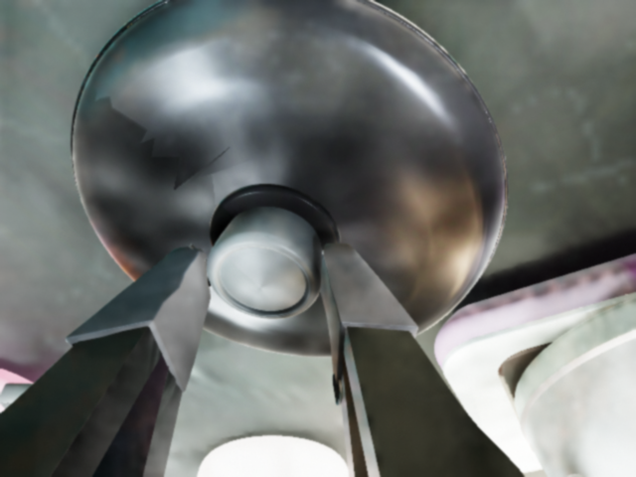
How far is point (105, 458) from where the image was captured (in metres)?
0.08

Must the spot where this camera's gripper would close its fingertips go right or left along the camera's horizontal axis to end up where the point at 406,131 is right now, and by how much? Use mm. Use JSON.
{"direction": "right", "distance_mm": 31}

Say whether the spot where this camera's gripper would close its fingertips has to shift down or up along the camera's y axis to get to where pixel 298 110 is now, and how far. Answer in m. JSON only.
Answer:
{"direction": "up", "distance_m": 0.033}

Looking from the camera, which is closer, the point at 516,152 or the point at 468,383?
the point at 516,152

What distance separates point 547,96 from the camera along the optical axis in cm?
13.2

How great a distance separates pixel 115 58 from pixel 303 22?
1.58 inches

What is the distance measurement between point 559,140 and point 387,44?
9.1 centimetres

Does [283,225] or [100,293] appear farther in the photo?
[100,293]

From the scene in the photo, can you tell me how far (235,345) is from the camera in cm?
21.8

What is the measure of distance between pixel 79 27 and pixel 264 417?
0.762 feet

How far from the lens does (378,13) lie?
81 millimetres

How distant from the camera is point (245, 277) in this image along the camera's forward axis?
9.5 cm

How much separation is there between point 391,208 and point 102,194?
7.2 cm

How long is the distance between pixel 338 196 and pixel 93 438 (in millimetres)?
65

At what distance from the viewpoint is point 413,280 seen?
0.368 ft

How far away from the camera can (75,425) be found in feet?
0.19

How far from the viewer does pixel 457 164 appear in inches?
3.63

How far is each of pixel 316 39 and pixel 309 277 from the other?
0.157ft

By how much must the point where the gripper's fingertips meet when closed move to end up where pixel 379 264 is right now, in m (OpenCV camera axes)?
(0.028, 0.000, 0.008)

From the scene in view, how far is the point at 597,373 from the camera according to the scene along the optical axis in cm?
13.9

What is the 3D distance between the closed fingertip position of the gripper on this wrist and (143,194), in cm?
3.5

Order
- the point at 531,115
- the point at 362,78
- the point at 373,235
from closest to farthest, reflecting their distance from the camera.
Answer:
the point at 362,78, the point at 373,235, the point at 531,115

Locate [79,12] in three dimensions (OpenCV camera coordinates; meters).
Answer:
(-0.064, -0.060, 0.115)

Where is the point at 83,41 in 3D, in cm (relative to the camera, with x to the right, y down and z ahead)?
(-6.5, -5.5, 11.9)

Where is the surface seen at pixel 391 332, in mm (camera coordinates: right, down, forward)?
(12, 16, 71)

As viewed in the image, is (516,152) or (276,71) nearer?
(276,71)

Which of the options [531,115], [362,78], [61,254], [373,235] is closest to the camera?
[362,78]
